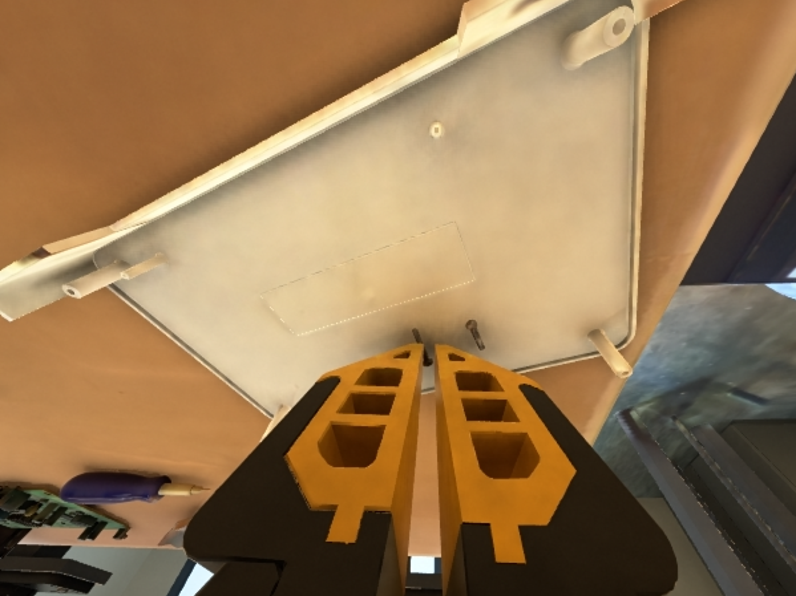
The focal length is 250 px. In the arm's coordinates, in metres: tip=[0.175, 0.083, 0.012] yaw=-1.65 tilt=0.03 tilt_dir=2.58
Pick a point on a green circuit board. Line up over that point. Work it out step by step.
Green circuit board: pixel (25, 502)
Going straight down, the gripper lands at: (428, 344)
Offset right in the picture ≈ -0.328 m
Offset up in the picture ≈ -0.190 m
Picture right, in the arm's axes = (cos(yaw), sin(yaw)) = (cos(-1.65), sin(-1.65)) = (-0.079, -0.997)
Picture up, in the arm's axes = (-sin(yaw), cos(yaw)) = (0.997, -0.079)
Move = offset right × picture right + offset up × picture up = -0.328 × (-0.079, -0.997) + (-0.190) × (0.997, -0.079) = (-0.164, 0.342) m
Goal = tip + move = (0.175, 0.083) + (-0.164, 0.342) = (0.011, 0.425) m
Length of the move = √((-0.164)² + 0.342²) = 0.379 m
Lined up already (within 0.02 m)? 0.379 ≥ 0.02, so no
